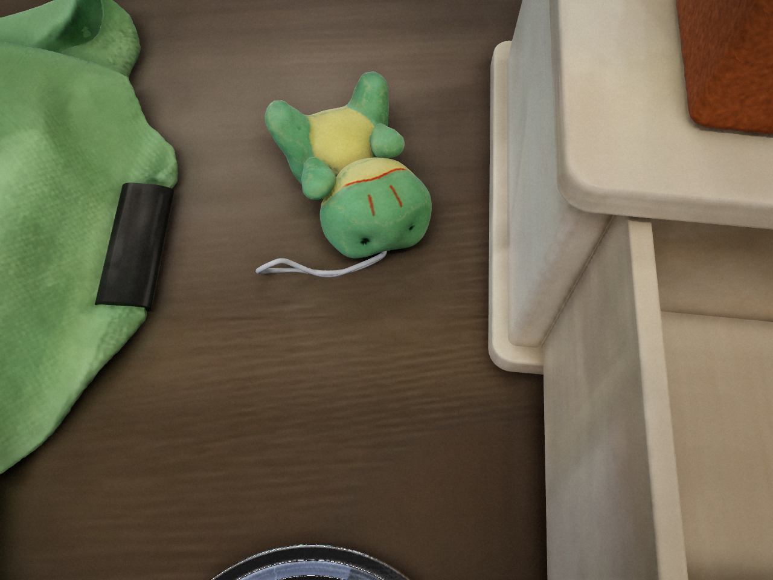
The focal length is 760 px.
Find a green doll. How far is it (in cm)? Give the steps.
Pixel: (337, 161)
Edge pixels: (306, 115), (354, 271)
Apparent span = √((354 − 306)² + (271 − 115)²) = 163 px
Real span ≈ 5.9 cm
Distance from the camera = focal length × real span / apparent span = 760 × 5.9 / 163 = 27.5 cm
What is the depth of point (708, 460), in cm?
23.7
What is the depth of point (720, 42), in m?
0.161
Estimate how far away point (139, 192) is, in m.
0.281
